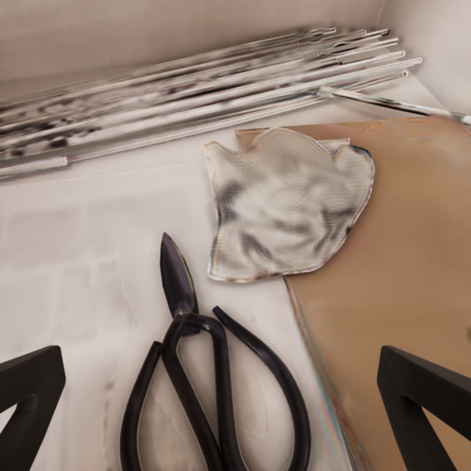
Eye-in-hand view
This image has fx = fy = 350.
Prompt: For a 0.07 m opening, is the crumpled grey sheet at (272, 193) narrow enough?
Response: No

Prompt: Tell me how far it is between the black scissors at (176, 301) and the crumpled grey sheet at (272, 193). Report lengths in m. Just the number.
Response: 0.084

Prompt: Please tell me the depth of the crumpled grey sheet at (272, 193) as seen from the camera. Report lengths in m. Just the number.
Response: 0.201

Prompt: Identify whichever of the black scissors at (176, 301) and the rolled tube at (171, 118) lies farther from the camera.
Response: rolled tube

